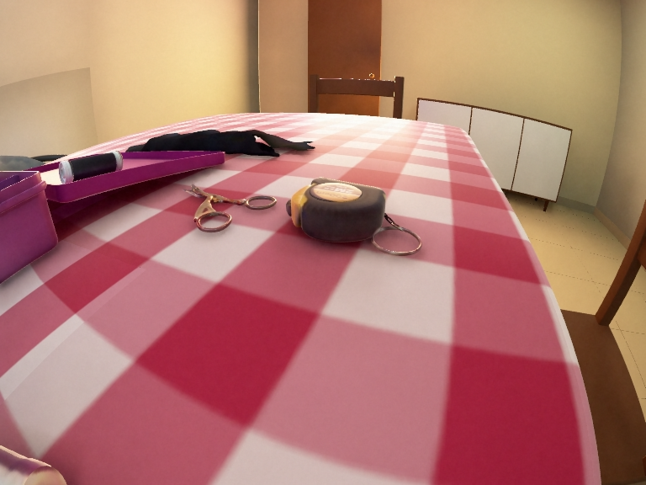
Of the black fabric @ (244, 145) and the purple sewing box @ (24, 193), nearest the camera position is the purple sewing box.
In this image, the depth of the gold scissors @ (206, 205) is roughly 173mm.
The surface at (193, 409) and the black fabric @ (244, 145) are 288mm apart.
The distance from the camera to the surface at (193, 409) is 63mm.
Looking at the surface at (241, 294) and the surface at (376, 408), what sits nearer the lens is the surface at (376, 408).
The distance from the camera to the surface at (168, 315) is 93mm.
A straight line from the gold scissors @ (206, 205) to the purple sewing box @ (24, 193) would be 115mm long.
